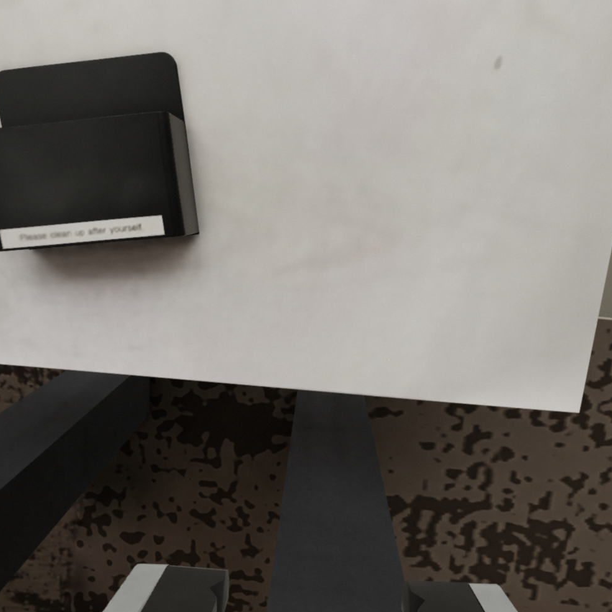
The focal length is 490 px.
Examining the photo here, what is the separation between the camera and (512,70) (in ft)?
1.016

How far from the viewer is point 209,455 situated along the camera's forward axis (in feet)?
3.936

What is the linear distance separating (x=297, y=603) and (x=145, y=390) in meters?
0.769

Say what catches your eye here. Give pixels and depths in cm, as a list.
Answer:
- black container [68, 123]: 28.6 cm

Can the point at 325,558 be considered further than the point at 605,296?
No

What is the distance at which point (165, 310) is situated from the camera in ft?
1.145

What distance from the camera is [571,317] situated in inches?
13.39

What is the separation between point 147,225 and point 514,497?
3.945ft

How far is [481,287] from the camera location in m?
0.338

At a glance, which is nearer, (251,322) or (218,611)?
(218,611)

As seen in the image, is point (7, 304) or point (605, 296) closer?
point (7, 304)

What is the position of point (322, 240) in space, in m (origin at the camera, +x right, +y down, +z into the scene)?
(0.011, -0.045, 0.335)

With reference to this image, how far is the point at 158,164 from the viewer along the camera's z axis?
29.0cm

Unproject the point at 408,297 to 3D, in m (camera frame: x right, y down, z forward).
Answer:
(0.072, -0.006, 0.341)

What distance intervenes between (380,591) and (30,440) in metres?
0.564

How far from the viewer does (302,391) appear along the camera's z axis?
3.335 feet

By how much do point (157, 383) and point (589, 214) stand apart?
1.033 metres

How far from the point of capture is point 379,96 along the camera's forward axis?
0.315 metres
